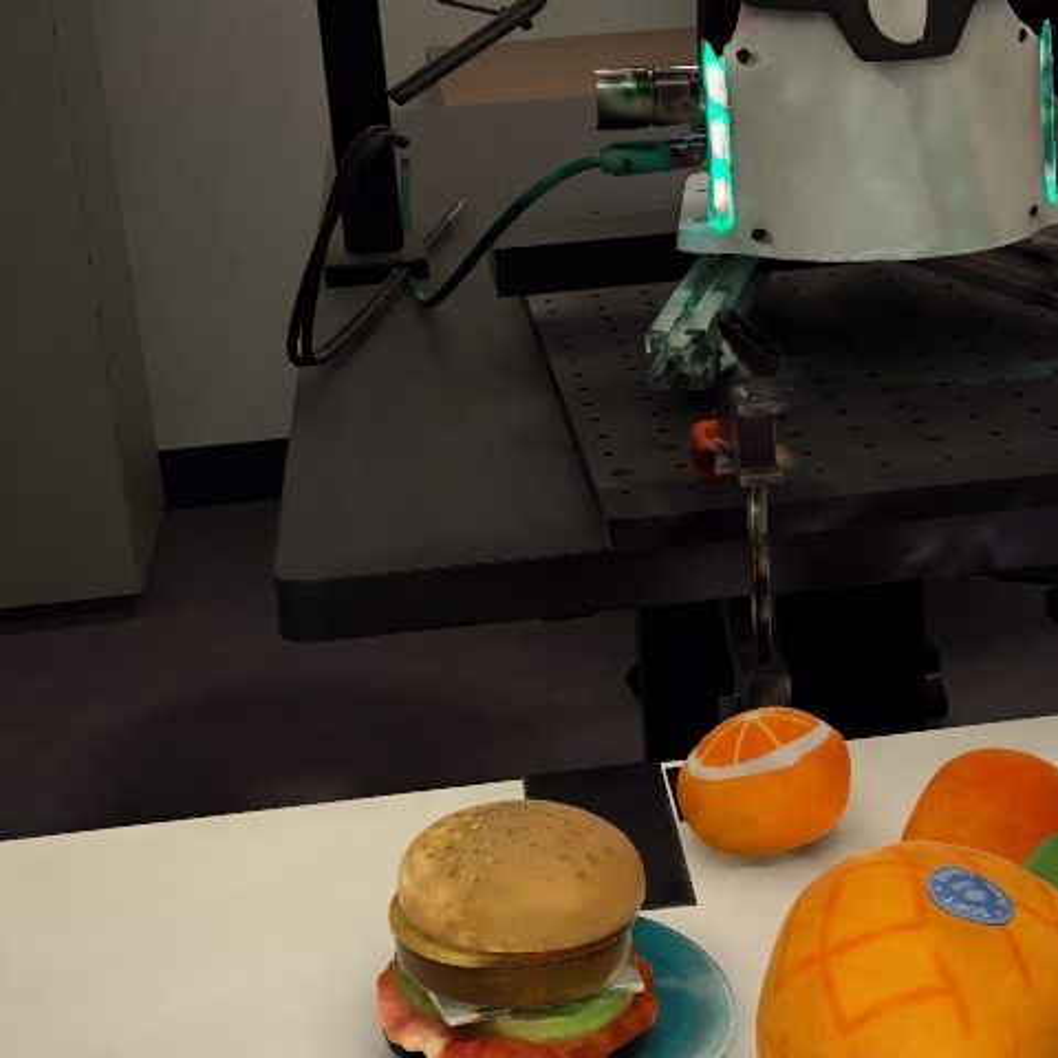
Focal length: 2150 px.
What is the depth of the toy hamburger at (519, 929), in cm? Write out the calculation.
Physical span ≈ 6.4 cm
Edge pixels: (390, 929), (629, 929)
Span in pixels = 629 - 390 = 239 px
Distance = focal length * physical span / span in pixels = 2150 * 6.4 / 239 = 57.6 cm
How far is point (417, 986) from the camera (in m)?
0.589
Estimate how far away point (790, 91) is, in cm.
90.9
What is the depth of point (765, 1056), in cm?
50.5
